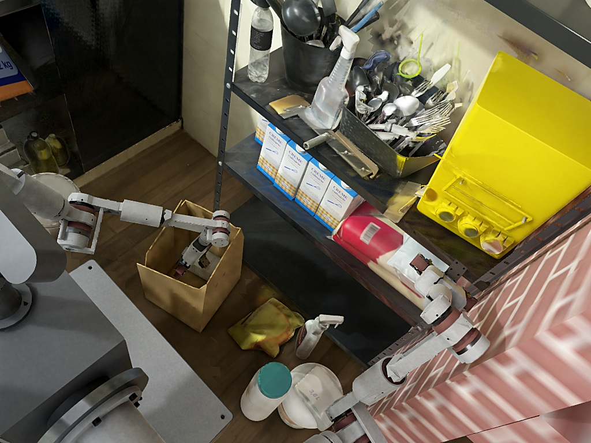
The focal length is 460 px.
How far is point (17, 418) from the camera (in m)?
0.515
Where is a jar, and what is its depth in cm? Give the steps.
Position in the image: (262, 386)
Edges: (250, 381), (281, 401)
Size in the image = sqrt((281 - 250)^2 + (401 - 381)^2) = 37 px
Actual size: about 10.4 cm
Depth = focal length * actual size / size in the image = 460 * 10.4 / 37 = 129.3 cm
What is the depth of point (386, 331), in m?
1.644
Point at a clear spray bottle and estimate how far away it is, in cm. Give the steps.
Position in the image: (331, 98)
Edges: (319, 84), (348, 95)
Size in the image = sqrt((348 - 319)^2 + (95 - 84)^2) = 31 px
Actual size: about 7.5 cm
Depth = focal length * actual size / size in the image = 460 * 7.5 / 31 = 111.3 cm
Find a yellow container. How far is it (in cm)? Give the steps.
Position in the image: (498, 160)
Edges: (468, 241), (563, 85)
Size in the image = sqrt((563 - 468)^2 + (241 - 85)^2) = 183 px
Actual size: about 35.5 cm
Depth = focal length * actual size / size in the image = 460 * 35.5 / 183 = 89.2 cm
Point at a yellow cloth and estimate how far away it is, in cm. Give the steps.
Position in the image: (270, 330)
Edges: (245, 349), (287, 307)
Size in the image = sqrt((287 - 245)^2 + (349 - 307)^2) = 59 px
Actual size: about 21.4 cm
Depth = focal length * actual size / size in the image = 460 * 21.4 / 59 = 166.8 cm
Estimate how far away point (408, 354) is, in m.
0.716
